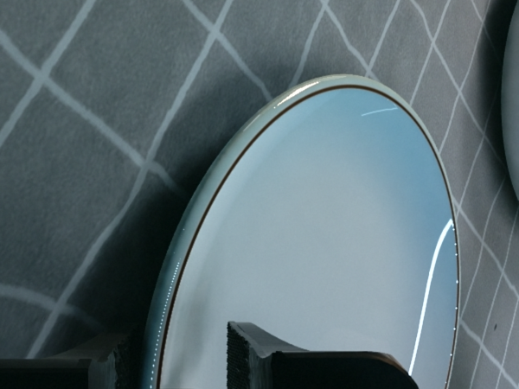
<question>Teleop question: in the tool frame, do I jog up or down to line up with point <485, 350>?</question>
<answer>down</answer>
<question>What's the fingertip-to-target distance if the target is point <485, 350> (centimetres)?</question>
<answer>25.8</answer>
